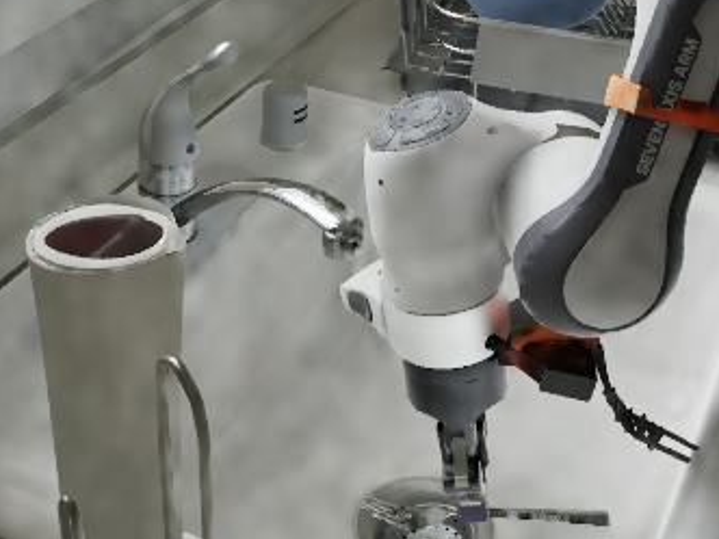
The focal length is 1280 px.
[request] Between the faucet spout near [291, 193] and the air gap cap near [286, 124], what's closest to the camera?
[reply] It's the faucet spout.
[request] Any idea how far the faucet spout near [291, 193] is from the air gap cap near [286, 124]?
[reply] ~343mm
[request] Does the fork near [436, 516] sit beyond the 530mm mark from the camera? Reply YES or NO.
[reply] YES.
[request] Next: depth of point [269, 401] minus depth of point [678, 141].
[reply] 384mm more distance.
[request] How much distance separates the camera from point [107, 146]?
[reply] Approximately 1109mm.
[request] Is point [297, 416] out past 460mm from the camera? Reply YES or NO.
[reply] YES.
